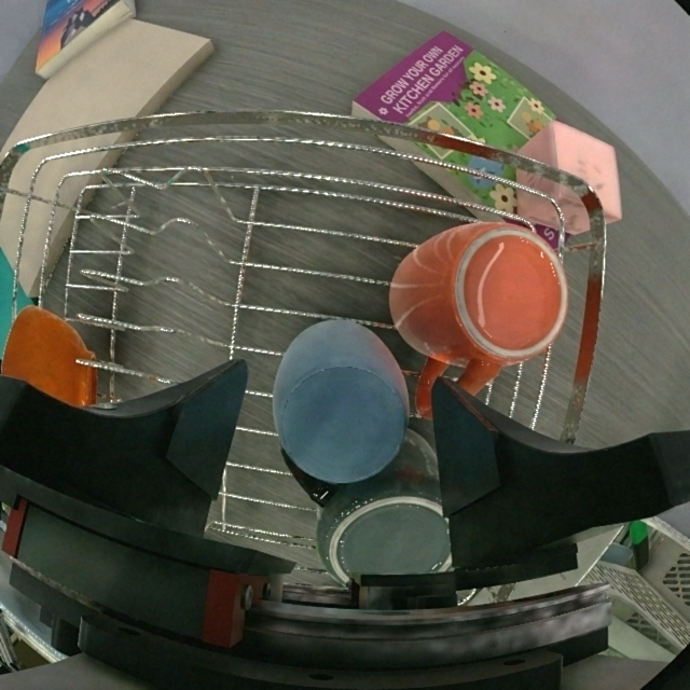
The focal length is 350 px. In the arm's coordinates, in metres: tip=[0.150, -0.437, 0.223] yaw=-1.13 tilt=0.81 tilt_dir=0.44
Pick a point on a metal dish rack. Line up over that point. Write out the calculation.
Metal dish rack: pixel (596, 225)
Spot straight below the gripper: (342, 339)
Error right in the image ≈ 0.139 m
Error up in the image ≈ 0.086 m
Image right, in the arm's axes = (cos(yaw), sin(yaw)) = (cos(-1.13), sin(-1.13)) = (0.427, -0.904)
Image up, in the arm's axes = (-sin(yaw), cos(yaw)) = (0.904, 0.427)
Move = error right × image right + error up × image up = 0.139 × (0.427, -0.904) + 0.086 × (0.904, 0.427) = (0.137, -0.089) m
Target = tip + move = (0.150, -0.437) + (0.137, -0.089) = (0.287, -0.526) m
Distance to move = √(0.137² + (-0.089)²) = 0.163 m
Lined up already (within 0.02 m)? 0.163 ≥ 0.02, so no
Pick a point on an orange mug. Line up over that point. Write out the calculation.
Orange mug: pixel (506, 290)
Spot straight below the gripper: (342, 339)
Error right in the image ≈ 0.067 m
Error up in the image ≈ 0.037 m
Image right, in the arm's axes = (cos(yaw), sin(yaw)) = (cos(-1.13), sin(-1.13)) = (0.427, -0.904)
Image up, in the arm's axes = (-sin(yaw), cos(yaw)) = (0.904, 0.427)
Move = error right × image right + error up × image up = 0.067 × (0.427, -0.904) + 0.037 × (0.904, 0.427) = (0.062, -0.045) m
Target = tip + move = (0.150, -0.437) + (0.062, -0.045) = (0.212, -0.482) m
Distance to move = √(0.062² + (-0.045)²) = 0.077 m
Lined up already (within 0.02 m)? 0.077 ≥ 0.02, so no
